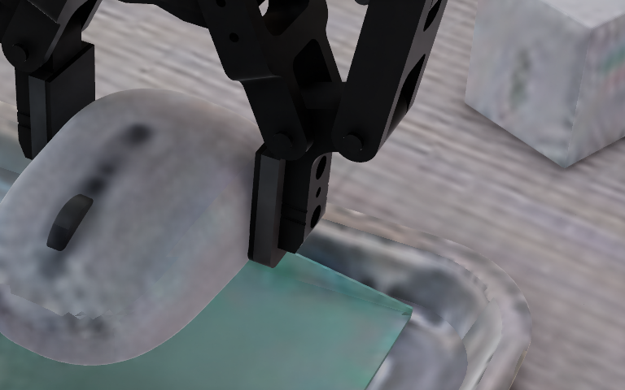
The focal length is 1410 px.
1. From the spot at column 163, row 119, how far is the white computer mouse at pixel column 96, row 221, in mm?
That's roughly 38 millimeters.
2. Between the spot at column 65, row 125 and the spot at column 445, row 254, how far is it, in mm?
Somewhere around 152 millimeters.
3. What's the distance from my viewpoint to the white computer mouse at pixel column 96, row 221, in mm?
It's roughly 338 millimeters from the lens.
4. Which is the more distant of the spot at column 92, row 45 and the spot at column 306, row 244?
The spot at column 306, row 244.
